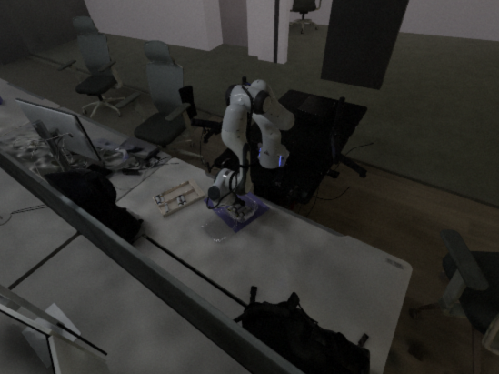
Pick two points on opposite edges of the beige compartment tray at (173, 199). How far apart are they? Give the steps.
Actual span ≈ 28.0 cm
Edge pixels: (158, 207), (198, 187)
Span in the image = sqrt((198 - 158)^2 + (207 - 187)^2) = 45 px
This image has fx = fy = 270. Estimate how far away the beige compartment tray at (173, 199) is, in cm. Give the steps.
Distance from the camera = focal length * actual span / span in the image = 270 * 28.0 / 45 = 168.0 cm
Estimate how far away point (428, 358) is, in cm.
161.2
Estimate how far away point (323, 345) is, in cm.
77.8
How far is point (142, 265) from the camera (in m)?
1.01
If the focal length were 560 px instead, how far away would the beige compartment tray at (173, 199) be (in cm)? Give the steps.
Distance from the camera = focal length * actual span / span in the image = 560 * 28.0 / 45 = 348.4 cm
